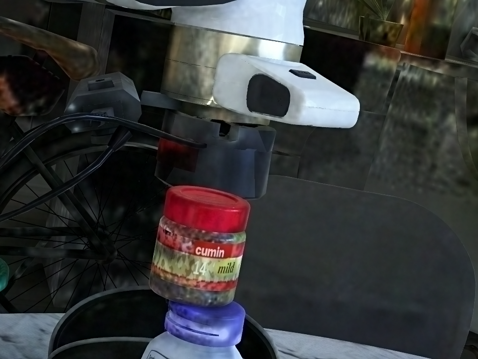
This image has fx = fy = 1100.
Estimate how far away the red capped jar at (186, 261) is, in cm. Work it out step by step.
True size: about 4.5 cm
Opposite edges: (153, 255), (238, 272)
Size in the image = sqrt((238 - 153)^2 + (272 - 255)^2) = 87 px
Distance from the camera = focal length * true size / size in the image = 1100 * 4.5 / 87 = 56.9 cm
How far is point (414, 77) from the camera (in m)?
2.128
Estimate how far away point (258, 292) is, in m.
1.523
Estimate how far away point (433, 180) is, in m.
2.097
